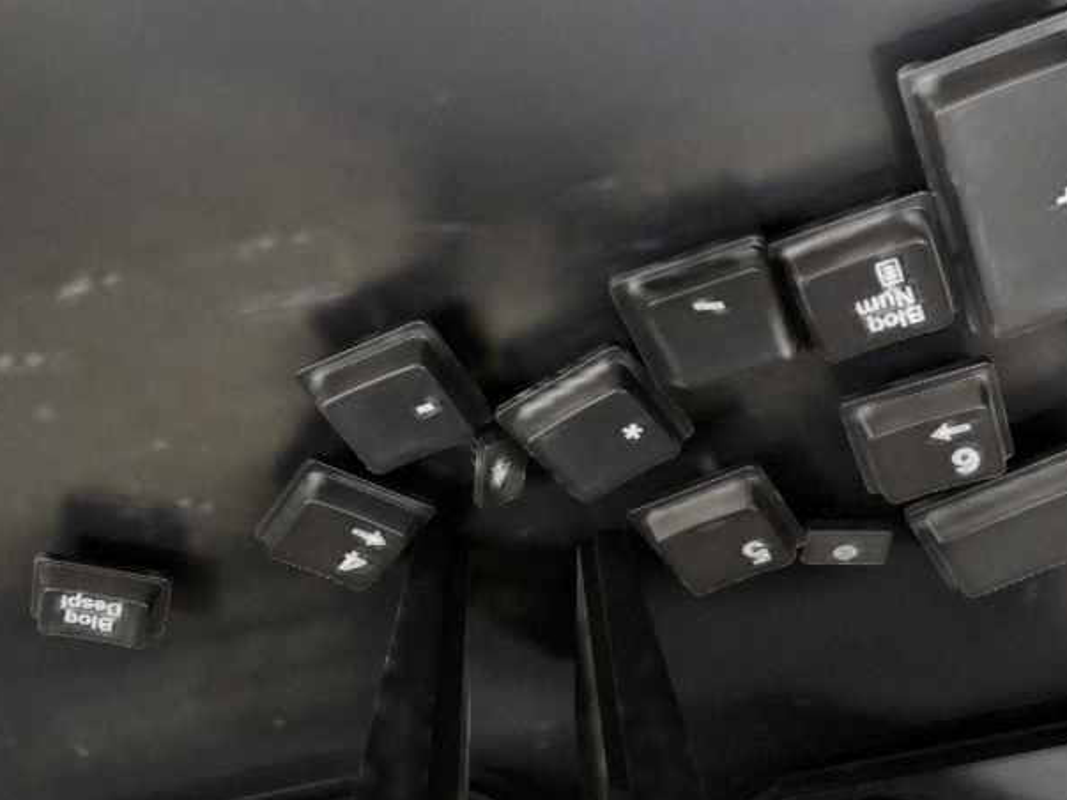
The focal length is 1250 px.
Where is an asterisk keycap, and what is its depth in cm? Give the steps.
Location: (563, 413)
Opposite edges: (537, 460), (657, 389)
Size in the image = √((657 - 537)² + (460 - 389)²) = 139 px
Physical size ≈ 1.7 cm
Distance = focal length · physical size / size in the image = 1250 · 1.7 / 139 = 15.3 cm
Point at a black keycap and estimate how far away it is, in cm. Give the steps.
Location: (731, 296)
Opposite edges: (635, 342), (781, 290)
Size in the image = √((781 - 635)² + (342 - 290)²) = 155 px
Physical size ≈ 1.7 cm
Distance = focal length · physical size / size in the image = 1250 · 1.7 / 155 = 13.7 cm
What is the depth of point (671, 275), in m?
0.14
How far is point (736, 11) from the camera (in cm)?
12.5
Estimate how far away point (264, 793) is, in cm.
20.9
